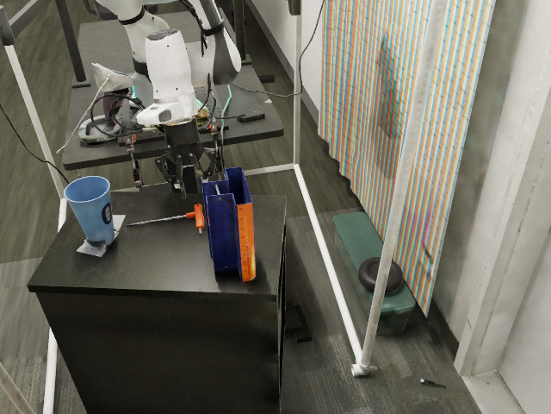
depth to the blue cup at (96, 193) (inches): 44.7
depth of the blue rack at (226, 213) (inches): 38.8
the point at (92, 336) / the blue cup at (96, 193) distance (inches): 12.3
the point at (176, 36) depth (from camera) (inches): 42.6
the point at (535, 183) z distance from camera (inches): 57.0
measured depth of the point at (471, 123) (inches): 65.4
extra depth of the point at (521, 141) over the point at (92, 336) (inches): 9.8
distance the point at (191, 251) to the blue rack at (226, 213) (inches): 7.2
